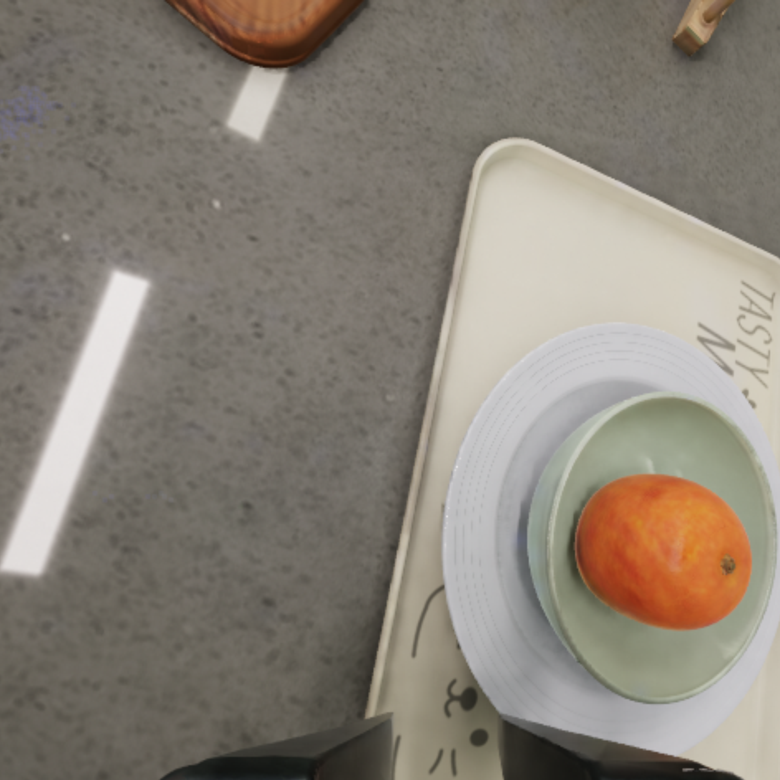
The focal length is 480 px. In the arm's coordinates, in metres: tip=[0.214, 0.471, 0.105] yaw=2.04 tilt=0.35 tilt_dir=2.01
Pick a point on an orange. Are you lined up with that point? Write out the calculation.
Orange: pixel (661, 521)
Where the gripper would land: (384, 636)
Offset right in the image ≈ 0.109 m
Offset up in the image ≈ 0.054 m
Image right, in the arm's axes = (cos(yaw), sin(yaw)) = (cos(2.04), sin(2.04)) = (-0.452, 0.892)
Image up, in the arm's axes = (-sin(yaw), cos(yaw)) = (-0.892, -0.452)
Move = offset right * image right + offset up * image up = 0.109 * (-0.452, 0.892) + 0.054 * (-0.892, -0.452) = (-0.097, 0.073) m
Target = tip + move = (0.214, 0.471) + (-0.097, 0.073) = (0.117, 0.544) m
Length of the move = sqrt((-0.097)^2 + 0.073^2) = 0.121 m
Lined up (within 0.02 m)? 0.121 >= 0.02, so no
